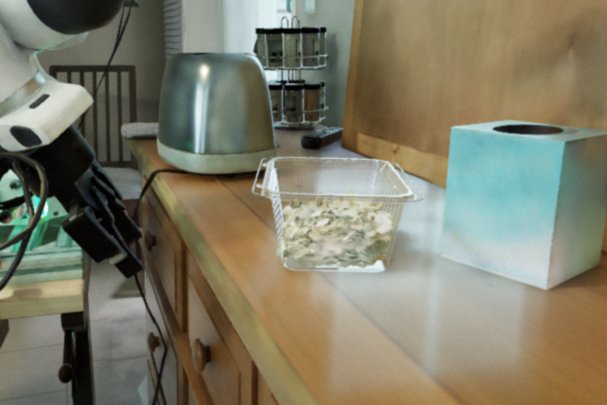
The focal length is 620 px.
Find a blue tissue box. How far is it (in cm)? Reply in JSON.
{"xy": [528, 215], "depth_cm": 54.1}
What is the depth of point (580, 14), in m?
0.671
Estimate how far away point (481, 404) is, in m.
0.361
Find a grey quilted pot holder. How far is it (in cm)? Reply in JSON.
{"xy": [143, 131], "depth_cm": 136.7}
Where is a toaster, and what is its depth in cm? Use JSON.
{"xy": [204, 135], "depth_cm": 92.2}
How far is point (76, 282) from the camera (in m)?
0.882
